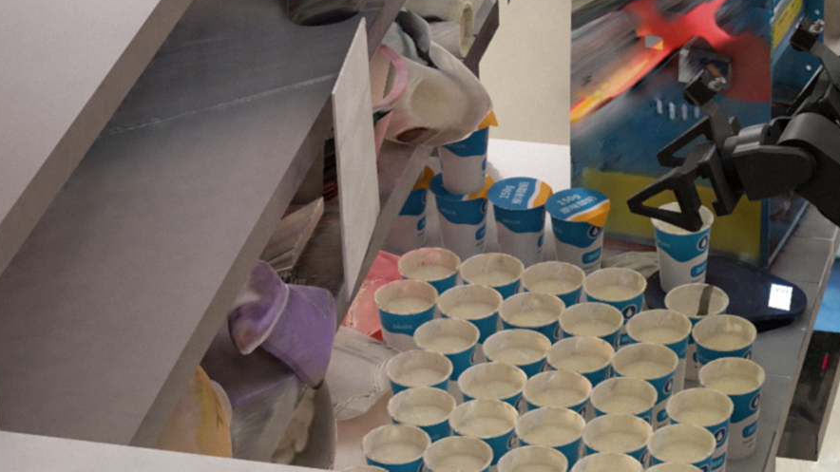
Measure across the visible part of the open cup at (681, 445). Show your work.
Actual size ≈ 7.0 cm
Endpoints: (647, 442), (714, 449)
Size in pixels = √((714 - 647)² + (449 - 442)²) = 67 px
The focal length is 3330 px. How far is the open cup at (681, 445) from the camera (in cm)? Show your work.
Depth = focal length · actual size / size in pixels = 3330 · 7.0 / 67 = 347.9 cm
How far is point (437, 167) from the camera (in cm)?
411.9
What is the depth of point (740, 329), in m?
3.62
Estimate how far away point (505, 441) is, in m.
3.46
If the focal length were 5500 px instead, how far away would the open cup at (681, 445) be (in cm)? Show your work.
Depth = focal length · actual size / size in pixels = 5500 · 7.0 / 67 = 574.6 cm
